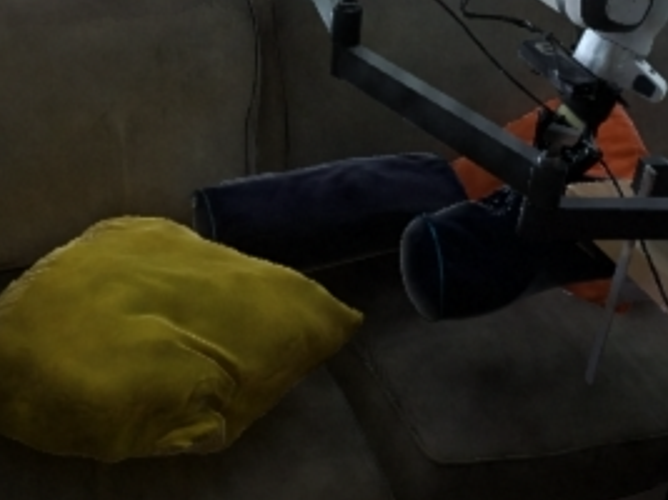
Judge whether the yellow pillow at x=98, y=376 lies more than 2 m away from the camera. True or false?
False.

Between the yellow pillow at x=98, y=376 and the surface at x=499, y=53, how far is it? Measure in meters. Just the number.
0.94

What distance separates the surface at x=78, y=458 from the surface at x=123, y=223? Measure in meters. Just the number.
0.33

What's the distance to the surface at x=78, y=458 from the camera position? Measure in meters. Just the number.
1.19

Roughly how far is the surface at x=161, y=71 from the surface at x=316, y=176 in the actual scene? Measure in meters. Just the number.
0.28

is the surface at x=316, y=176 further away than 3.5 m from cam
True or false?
False.

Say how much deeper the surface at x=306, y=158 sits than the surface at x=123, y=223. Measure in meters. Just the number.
0.27

